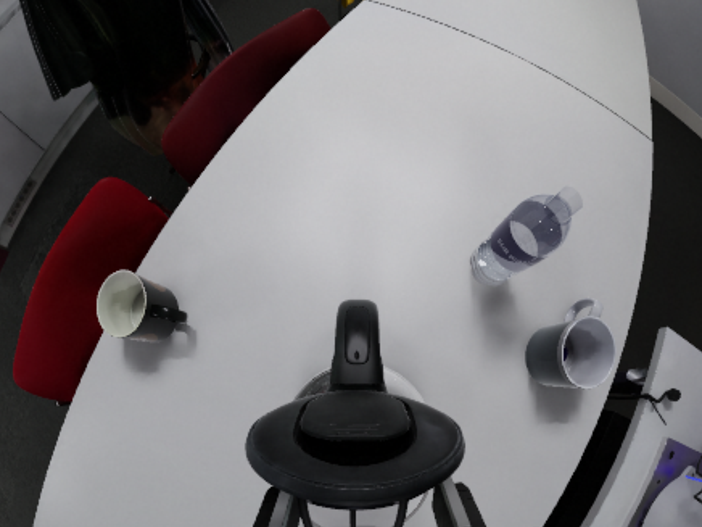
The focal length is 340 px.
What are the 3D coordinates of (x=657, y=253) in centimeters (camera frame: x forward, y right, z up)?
(119.6, 147.7, 3.1)

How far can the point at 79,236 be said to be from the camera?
0.497 meters

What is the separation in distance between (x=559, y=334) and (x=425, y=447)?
0.307 meters

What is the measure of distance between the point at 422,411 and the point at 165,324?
38.7 cm

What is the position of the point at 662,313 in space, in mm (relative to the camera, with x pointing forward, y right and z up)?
(1120, 1436, -248)

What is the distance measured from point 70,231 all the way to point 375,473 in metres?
0.653

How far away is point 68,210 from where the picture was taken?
1.348 meters

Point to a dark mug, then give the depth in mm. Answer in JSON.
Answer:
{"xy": [158, 310], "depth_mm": 379}

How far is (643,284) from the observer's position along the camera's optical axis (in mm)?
1162

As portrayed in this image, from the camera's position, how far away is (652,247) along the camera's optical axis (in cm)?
120.5

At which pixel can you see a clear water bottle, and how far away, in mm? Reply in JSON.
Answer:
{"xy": [545, 211], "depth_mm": 272}

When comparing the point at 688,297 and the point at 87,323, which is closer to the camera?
the point at 87,323

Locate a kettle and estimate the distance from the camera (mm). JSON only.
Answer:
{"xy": [350, 432], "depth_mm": 142}

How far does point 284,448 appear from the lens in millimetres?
135

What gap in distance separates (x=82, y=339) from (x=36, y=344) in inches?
4.94

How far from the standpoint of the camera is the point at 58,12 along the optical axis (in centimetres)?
39.2

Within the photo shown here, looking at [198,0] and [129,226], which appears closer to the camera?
[129,226]

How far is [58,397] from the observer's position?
19.12 inches

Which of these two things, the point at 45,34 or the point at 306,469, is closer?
the point at 306,469

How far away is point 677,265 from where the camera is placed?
1.175 metres
